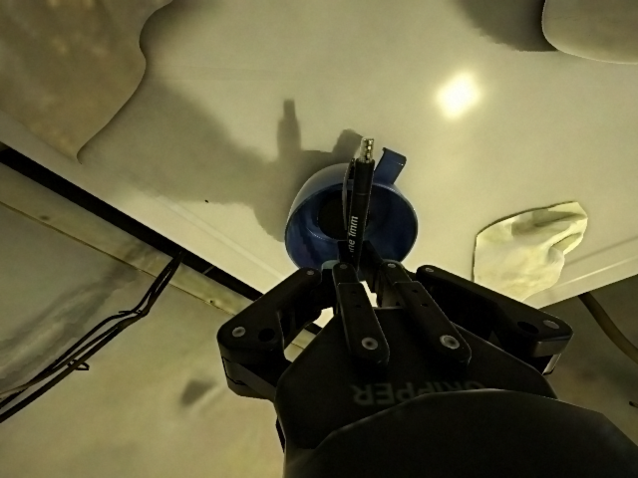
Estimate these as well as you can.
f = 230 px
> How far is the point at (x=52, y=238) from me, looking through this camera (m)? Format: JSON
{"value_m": 0.259}
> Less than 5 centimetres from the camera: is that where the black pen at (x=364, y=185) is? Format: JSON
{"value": false}
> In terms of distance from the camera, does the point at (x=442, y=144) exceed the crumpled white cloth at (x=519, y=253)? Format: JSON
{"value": false}
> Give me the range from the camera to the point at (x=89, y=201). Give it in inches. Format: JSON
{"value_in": 11.9}
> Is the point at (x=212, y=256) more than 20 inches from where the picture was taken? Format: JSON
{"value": false}
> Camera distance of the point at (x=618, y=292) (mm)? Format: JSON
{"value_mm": 480}
